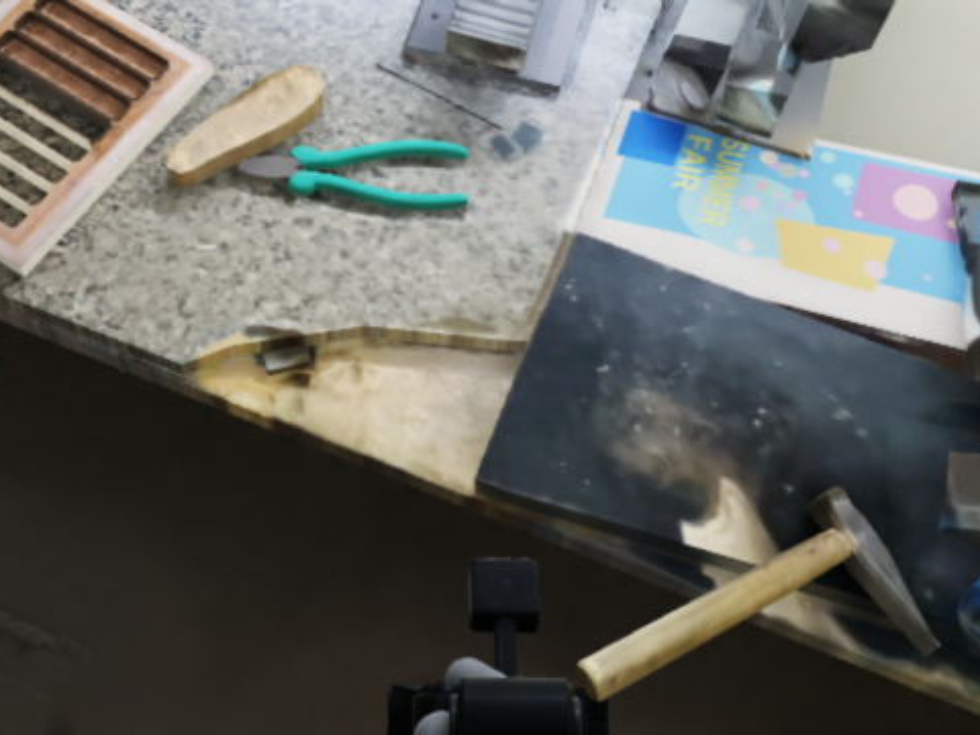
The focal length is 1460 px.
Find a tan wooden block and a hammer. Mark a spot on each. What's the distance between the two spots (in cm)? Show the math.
Tan wooden block: pixel (229, 143), depth ≈ 113.0 cm
Hammer: pixel (864, 552), depth ≈ 98.8 cm
Gap in the image plane ≈ 53.9 cm
Depth gap = 113.0 − 98.8 = 14.2 cm
Distance = √(gap in the image plane² + depth gap²) = √(53.9² + 14.2²) = 55.7 cm
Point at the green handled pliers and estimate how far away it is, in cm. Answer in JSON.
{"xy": [303, 162], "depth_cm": 113.9}
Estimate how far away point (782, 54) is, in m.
1.02
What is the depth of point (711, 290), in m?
1.10
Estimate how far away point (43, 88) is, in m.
1.17
